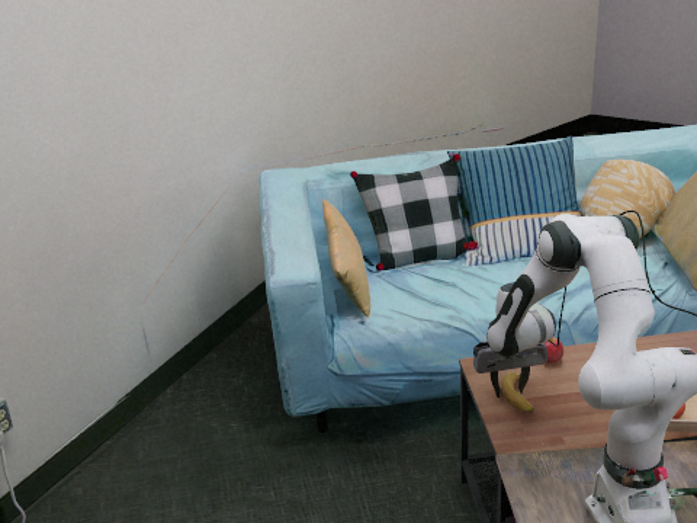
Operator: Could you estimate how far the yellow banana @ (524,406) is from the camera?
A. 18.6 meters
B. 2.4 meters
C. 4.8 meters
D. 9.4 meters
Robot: B
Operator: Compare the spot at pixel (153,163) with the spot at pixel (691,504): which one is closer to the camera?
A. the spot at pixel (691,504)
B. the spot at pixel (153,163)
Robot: A
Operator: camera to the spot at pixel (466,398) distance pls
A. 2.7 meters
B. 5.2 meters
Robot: A
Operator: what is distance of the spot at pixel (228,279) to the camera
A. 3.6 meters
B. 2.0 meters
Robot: A
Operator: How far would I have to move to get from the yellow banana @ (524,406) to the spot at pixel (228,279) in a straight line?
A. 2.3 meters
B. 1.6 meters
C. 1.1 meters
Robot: B
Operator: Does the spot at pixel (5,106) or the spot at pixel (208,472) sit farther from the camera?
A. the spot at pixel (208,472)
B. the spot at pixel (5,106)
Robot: A
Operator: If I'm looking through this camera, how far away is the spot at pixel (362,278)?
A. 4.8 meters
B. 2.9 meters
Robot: B
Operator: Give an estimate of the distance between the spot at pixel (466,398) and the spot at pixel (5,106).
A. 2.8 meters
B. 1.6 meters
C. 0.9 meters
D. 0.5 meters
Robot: B
